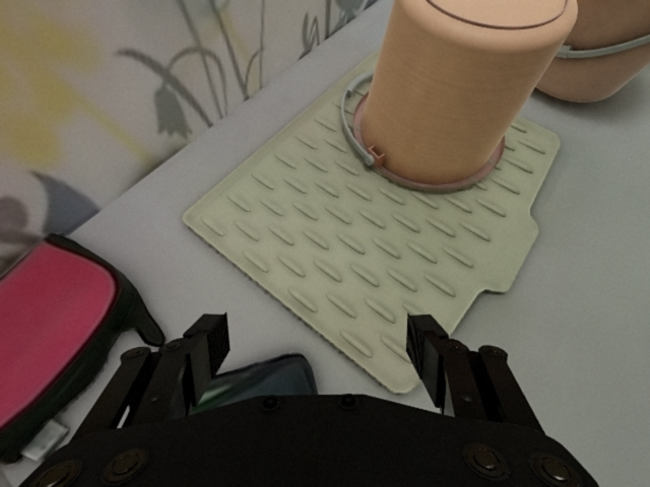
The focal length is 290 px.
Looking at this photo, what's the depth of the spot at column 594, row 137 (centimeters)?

38.7

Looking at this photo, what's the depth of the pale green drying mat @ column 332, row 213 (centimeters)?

32.7

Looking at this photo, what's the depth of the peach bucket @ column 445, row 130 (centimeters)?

27.7

